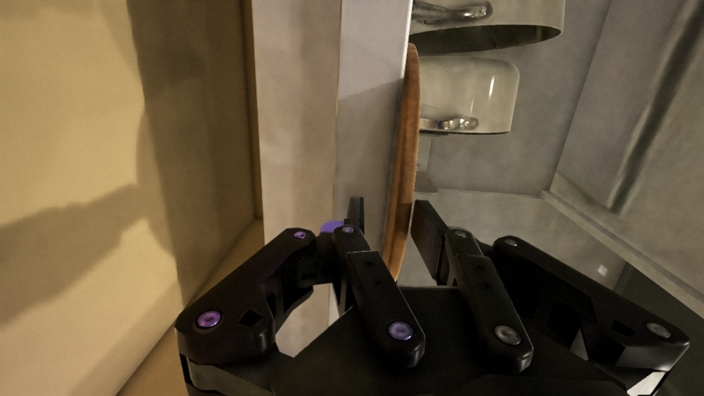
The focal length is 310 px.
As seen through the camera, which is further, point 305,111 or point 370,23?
point 305,111

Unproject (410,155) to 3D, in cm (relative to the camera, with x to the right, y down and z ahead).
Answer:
(3.0, -2.2, 16.1)

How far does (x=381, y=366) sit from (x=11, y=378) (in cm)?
19.9

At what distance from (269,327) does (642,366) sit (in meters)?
0.099

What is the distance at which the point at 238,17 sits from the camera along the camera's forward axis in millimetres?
375

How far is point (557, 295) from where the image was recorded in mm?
106

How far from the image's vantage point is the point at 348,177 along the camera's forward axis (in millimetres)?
197

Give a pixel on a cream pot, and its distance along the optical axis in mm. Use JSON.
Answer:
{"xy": [446, 105], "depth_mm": 517}

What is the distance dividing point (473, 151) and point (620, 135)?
0.995 ft

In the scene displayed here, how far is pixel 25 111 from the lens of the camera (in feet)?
0.490

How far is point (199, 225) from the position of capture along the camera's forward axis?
1.054 ft

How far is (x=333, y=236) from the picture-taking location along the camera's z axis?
0.124 metres

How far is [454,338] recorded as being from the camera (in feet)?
0.265

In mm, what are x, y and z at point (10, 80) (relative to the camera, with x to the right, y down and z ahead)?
(-157, -54, 142)

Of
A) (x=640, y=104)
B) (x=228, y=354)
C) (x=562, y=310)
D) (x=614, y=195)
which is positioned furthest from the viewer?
(x=614, y=195)

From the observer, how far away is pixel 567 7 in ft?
2.325

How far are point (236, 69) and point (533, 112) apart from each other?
2.433 ft

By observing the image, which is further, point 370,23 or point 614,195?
point 614,195
